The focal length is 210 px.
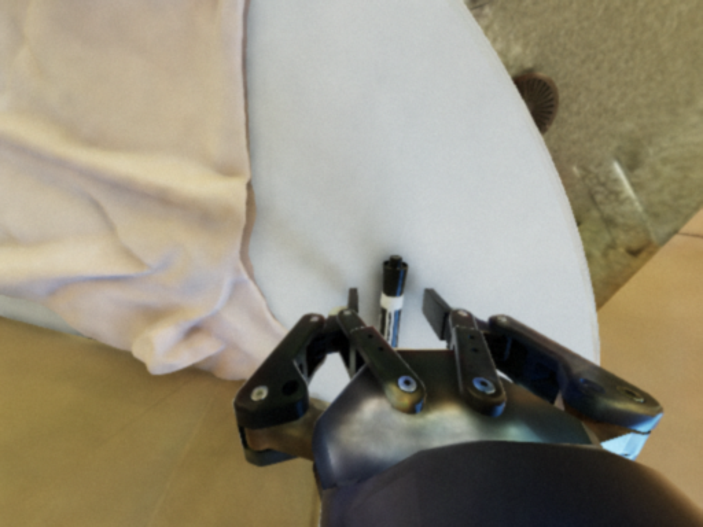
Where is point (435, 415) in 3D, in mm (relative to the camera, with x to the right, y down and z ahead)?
(26, 47, 64)

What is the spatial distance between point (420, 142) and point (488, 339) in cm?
12.5

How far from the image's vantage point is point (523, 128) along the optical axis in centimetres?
13.3

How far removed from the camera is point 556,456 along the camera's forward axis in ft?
0.11

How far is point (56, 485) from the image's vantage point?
11.4 centimetres

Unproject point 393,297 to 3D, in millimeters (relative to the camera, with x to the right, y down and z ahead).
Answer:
(31, 25, 154)

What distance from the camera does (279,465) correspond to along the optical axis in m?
0.15

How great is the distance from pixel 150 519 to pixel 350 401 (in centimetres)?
15.0

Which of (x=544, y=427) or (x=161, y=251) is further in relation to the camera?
(x=161, y=251)

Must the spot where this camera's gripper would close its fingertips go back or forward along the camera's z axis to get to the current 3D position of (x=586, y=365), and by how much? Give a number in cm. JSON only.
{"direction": "back", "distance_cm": 8.8}

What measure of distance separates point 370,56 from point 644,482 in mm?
179

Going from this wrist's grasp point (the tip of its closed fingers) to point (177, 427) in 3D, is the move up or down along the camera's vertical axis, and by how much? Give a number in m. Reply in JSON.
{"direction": "down", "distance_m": 0.092}

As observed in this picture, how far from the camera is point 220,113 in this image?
0.12 meters

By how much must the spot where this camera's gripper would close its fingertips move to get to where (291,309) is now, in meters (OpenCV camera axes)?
(-0.081, 0.012, 0.009)

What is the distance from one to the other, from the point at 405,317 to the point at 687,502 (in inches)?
5.89

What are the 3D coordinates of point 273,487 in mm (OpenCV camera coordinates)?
(-53, 153, 143)

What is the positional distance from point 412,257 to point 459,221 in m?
0.04

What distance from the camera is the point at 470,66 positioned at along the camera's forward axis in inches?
4.82

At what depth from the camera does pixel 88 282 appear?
5.76 inches

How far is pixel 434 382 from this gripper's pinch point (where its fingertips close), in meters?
0.09

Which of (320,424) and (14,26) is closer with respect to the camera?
(320,424)

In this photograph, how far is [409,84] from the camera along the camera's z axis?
0.412 ft

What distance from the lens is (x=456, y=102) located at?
5.05 inches

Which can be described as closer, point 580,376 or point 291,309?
point 580,376

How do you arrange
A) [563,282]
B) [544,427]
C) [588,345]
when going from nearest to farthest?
[544,427] → [563,282] → [588,345]

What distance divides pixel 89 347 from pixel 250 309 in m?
0.15

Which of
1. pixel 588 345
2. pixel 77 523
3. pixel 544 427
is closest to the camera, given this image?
pixel 544 427
